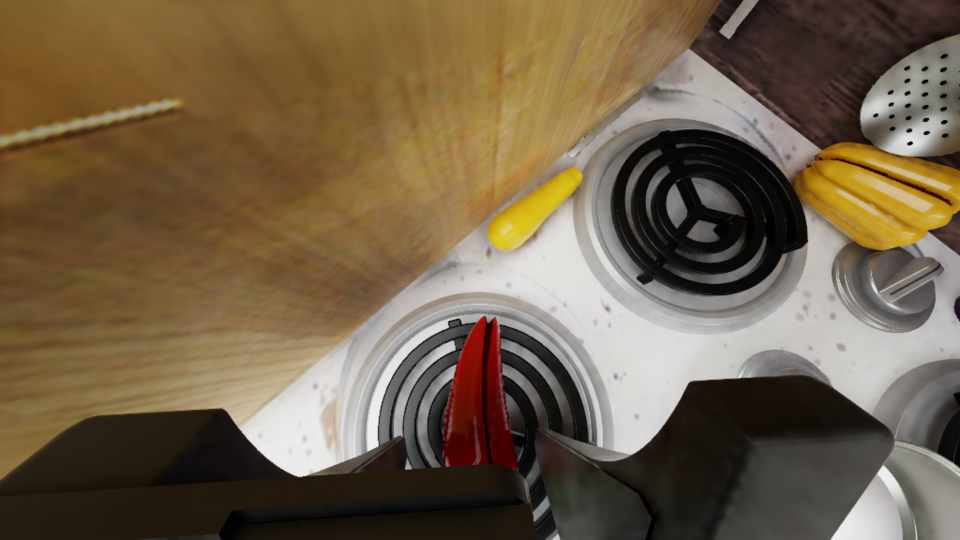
Relative to the camera, the yellow bell pepper at (907, 199) sits at a depth of 0.168m.
Distance from the claw tips to the yellow toy food at (529, 219) is estimated at 0.113m.
With respect to the gripper tips, the lateral displacement of the yellow bell pepper at (907, 199) is 0.220m right.
Centering the claw on the spot at pixel (339, 442) means moving it 0.068m left and 0.025m down.
The remaining forward travel before the fingers are even with the hob knob at (891, 288) is 0.047m.
